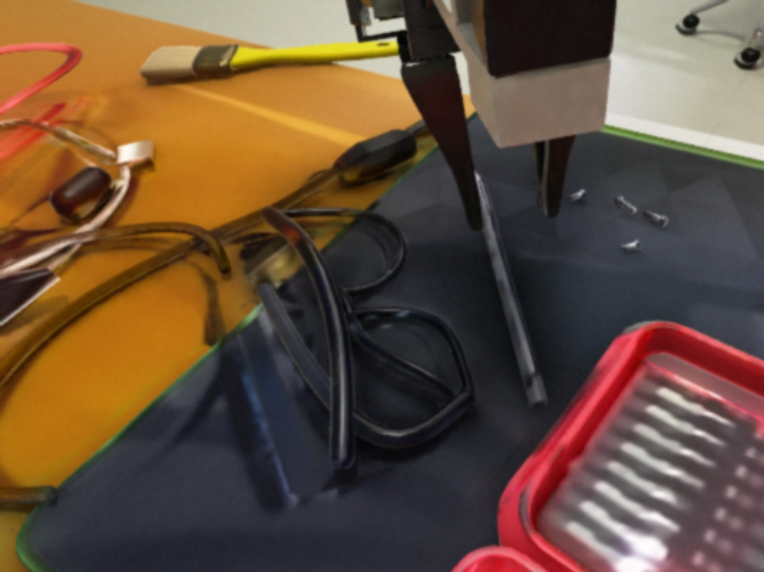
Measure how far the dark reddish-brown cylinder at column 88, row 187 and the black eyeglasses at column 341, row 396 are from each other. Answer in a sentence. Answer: As the crow flies, the dark reddish-brown cylinder at column 88, row 187 to the black eyeglasses at column 341, row 396 is 21.9 cm.
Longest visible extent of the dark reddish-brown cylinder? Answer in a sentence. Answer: In real life, the dark reddish-brown cylinder is about 3.4 cm long.
